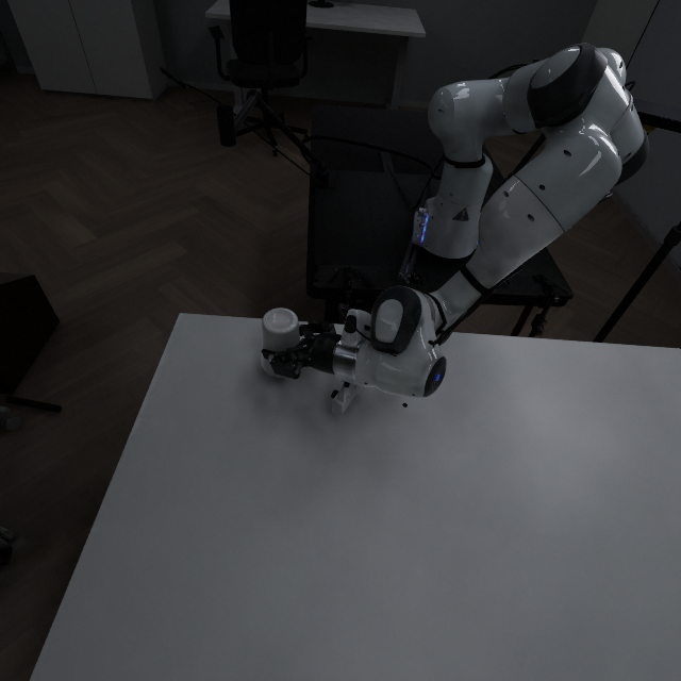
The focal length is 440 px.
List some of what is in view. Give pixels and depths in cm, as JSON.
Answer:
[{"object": "white cup", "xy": [283, 325], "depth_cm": 82.9}, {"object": "light stand", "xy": [671, 238], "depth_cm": 108.7}]

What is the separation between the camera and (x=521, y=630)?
2.091ft

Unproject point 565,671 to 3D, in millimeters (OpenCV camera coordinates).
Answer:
(310, 457, 607)

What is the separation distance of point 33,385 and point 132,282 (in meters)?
0.665

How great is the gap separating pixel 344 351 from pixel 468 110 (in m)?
0.538

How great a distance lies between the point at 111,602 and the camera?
62.7 centimetres

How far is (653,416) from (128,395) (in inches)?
66.21

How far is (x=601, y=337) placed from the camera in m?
1.351

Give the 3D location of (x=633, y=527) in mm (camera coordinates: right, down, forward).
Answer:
(499, 318, 751)

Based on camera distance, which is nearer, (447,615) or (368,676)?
(368,676)

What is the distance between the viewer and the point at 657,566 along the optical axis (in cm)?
71.0

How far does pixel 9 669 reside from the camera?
1.129 metres

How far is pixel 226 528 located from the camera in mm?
706

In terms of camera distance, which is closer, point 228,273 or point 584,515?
point 584,515

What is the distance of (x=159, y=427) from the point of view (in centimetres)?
82.0

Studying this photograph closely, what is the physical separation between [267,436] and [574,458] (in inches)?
22.81

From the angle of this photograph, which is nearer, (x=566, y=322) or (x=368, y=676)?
(x=368, y=676)

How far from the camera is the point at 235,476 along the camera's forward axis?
76.6 cm
